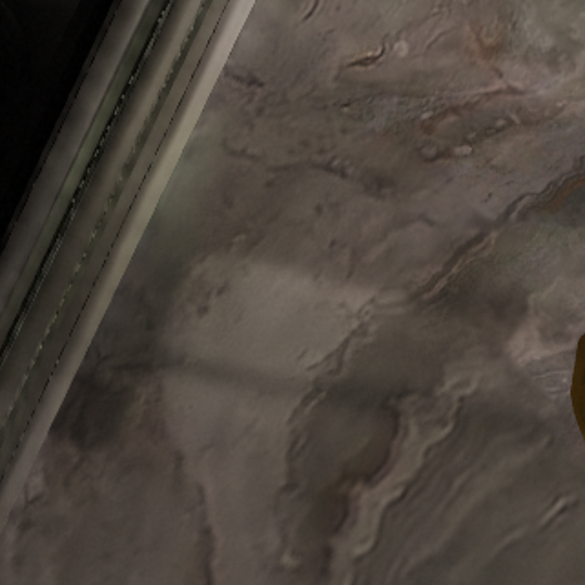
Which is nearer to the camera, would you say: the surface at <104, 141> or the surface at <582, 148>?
The surface at <582, 148>.

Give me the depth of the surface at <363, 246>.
~23.6 centimetres.

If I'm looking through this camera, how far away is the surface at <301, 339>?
~23.8 centimetres.

